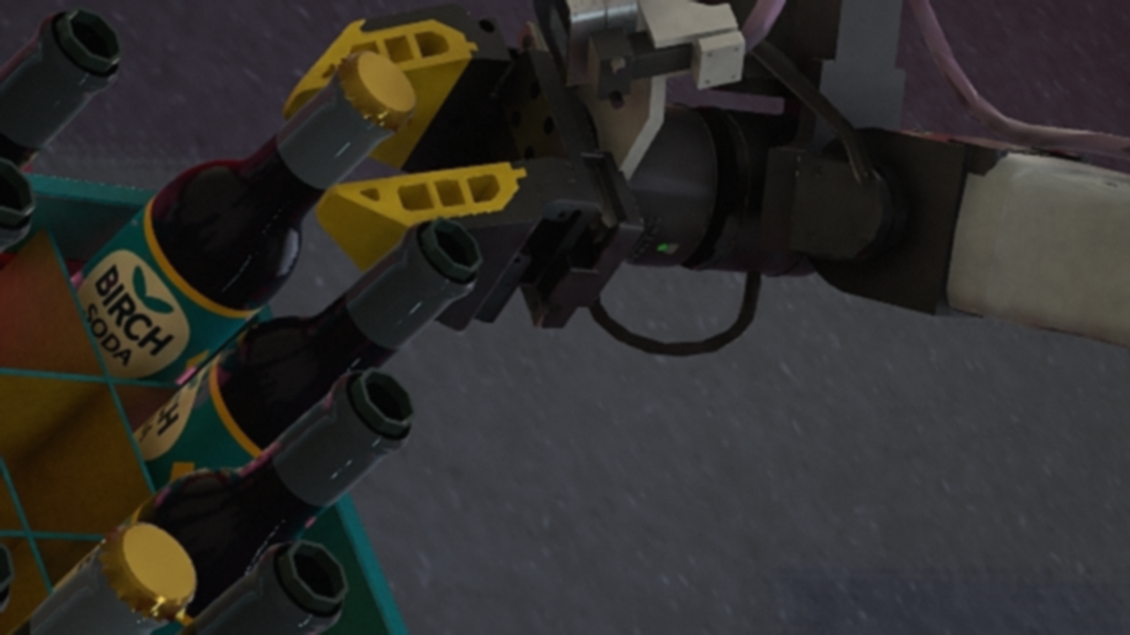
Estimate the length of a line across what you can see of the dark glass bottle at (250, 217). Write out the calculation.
Actual size ≈ 4.7 cm
Edge pixels: (198, 164), (295, 264)
Size in pixels = √((295 − 198)² + (264 − 164)²) = 139 px
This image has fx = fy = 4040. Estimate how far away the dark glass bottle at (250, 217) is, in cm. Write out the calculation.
Depth = focal length × actual size ÷ size in pixels = 4040 × 4.7 ÷ 139 = 136.6 cm
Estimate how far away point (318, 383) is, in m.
1.308
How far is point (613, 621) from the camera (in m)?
3.075
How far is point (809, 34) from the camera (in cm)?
139.1
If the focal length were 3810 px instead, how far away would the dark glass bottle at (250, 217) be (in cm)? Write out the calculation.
Depth = focal length × actual size ÷ size in pixels = 3810 × 4.7 ÷ 139 = 128.8 cm
